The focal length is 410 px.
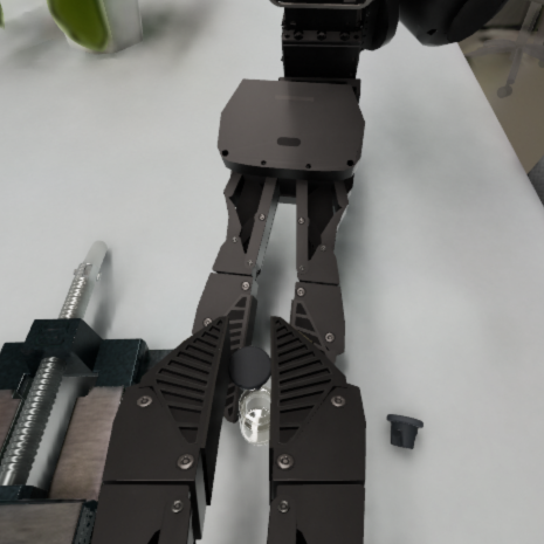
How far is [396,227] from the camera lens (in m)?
0.335

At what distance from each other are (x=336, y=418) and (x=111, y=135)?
0.406 meters

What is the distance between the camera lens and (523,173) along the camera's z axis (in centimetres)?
38.2

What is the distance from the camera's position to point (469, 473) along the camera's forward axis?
0.216 metres

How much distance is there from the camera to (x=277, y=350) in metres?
0.156

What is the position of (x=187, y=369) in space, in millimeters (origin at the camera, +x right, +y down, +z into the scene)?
(-30, 34, 147)

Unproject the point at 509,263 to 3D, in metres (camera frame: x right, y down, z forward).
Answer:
(0.180, -0.007, 0.309)

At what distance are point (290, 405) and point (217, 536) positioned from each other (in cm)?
11.2

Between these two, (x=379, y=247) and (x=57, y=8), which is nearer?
(x=379, y=247)

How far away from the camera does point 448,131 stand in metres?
0.431

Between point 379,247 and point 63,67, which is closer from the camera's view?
point 379,247

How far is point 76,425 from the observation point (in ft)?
0.680

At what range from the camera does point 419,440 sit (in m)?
0.227

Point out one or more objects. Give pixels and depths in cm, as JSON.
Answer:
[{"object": "black rubber stopper", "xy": [257, 360], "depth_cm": 17.7}]

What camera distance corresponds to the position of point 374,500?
0.685 ft

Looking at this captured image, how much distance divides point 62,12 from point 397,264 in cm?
51.3

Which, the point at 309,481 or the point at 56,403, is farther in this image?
the point at 56,403

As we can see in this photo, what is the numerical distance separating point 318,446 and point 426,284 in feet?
0.682
